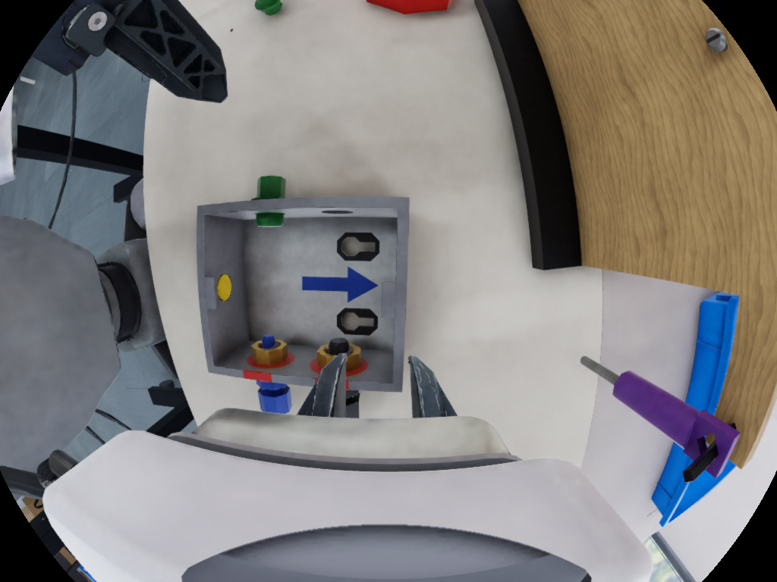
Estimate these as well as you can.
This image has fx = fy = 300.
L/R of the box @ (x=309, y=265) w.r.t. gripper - Left.
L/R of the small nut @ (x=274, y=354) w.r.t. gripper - Left.
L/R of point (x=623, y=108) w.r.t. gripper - Right.
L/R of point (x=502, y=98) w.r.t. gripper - Right.
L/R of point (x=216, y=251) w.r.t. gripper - Left.
